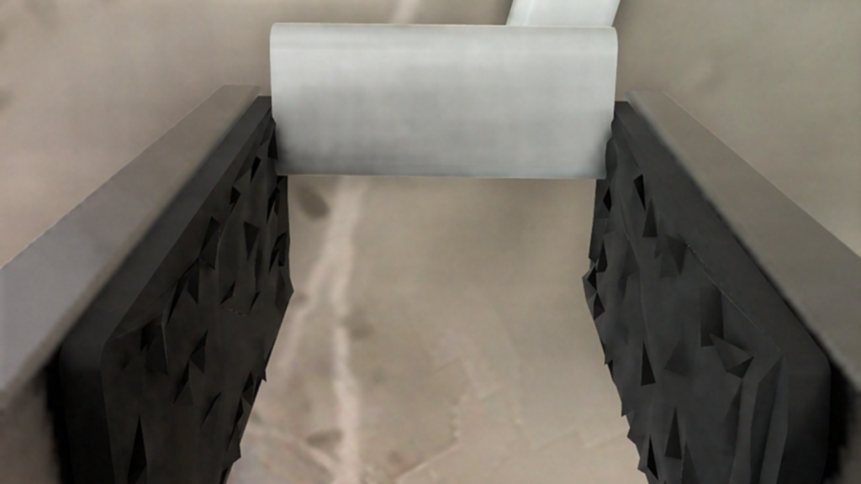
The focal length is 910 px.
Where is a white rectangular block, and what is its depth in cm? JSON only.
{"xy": [445, 117], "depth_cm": 8.4}
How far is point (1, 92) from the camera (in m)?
0.131
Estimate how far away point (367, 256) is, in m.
0.140
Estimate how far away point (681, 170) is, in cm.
6.8
